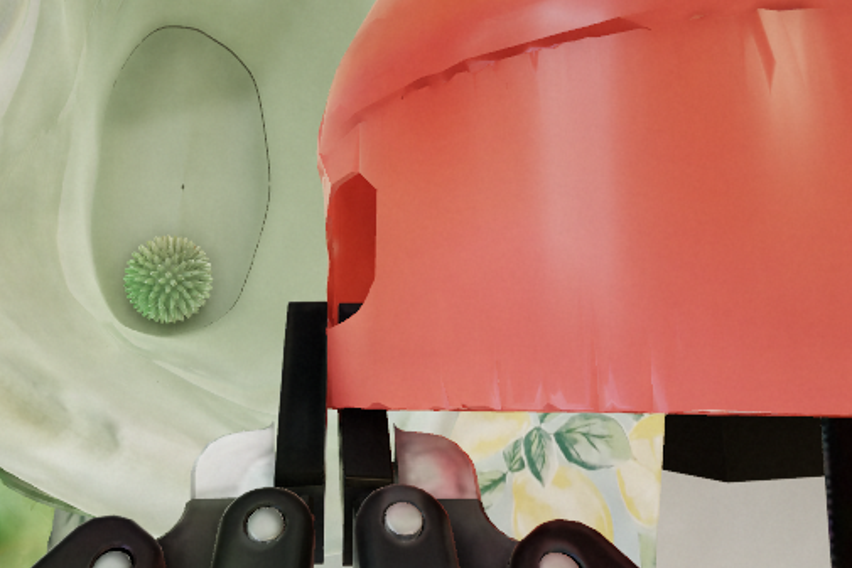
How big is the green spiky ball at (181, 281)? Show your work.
Actual span ≈ 4.4 cm
Edges: (125, 271), (212, 287)
Span in pixels = sqrt((212 - 125)^2 + (287 - 271)^2) = 88 px
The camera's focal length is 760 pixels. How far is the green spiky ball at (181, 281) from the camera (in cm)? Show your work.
Distance from the camera = focal length * actual span / span in pixels = 760 * 4.4 / 88 = 38.0 cm
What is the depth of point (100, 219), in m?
0.394
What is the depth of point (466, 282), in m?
0.090
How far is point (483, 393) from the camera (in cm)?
8.5
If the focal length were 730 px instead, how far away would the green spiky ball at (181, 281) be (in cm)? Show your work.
Distance from the camera = focal length * actual span / span in pixels = 730 * 4.4 / 88 = 36.5 cm
